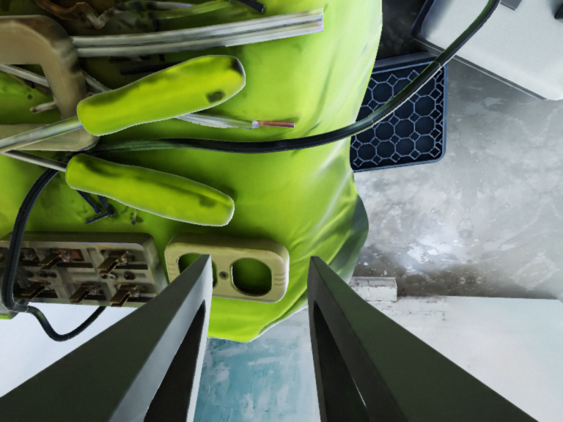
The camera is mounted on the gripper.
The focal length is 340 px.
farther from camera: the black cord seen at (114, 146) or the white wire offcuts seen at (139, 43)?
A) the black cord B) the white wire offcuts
A
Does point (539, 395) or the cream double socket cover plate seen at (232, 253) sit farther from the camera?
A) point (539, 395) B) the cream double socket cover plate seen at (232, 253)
A
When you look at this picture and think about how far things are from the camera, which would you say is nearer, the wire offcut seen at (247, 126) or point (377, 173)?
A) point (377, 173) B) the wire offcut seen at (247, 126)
B
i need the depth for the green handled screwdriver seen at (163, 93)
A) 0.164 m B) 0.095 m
A
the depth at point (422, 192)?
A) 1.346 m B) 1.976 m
A
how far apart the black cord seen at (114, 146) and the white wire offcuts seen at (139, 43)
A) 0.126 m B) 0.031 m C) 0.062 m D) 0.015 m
C
